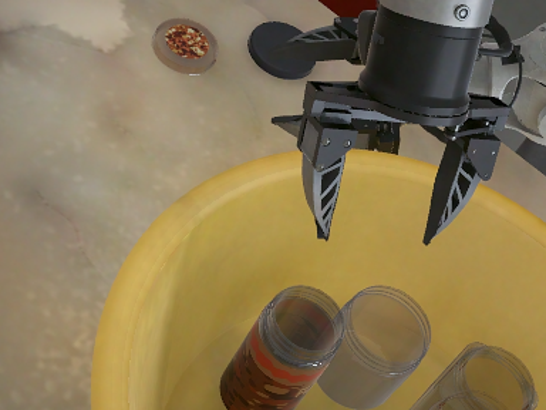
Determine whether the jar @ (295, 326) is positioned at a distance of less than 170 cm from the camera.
yes
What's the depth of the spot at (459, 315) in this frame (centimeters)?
106.9 cm
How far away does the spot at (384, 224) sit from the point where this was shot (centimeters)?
103.5 cm
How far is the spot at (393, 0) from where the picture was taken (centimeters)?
78.1 cm
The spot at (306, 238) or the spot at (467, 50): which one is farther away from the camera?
the spot at (306, 238)
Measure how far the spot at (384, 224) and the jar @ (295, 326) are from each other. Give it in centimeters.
12.8 cm
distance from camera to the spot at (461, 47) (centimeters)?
78.6 cm
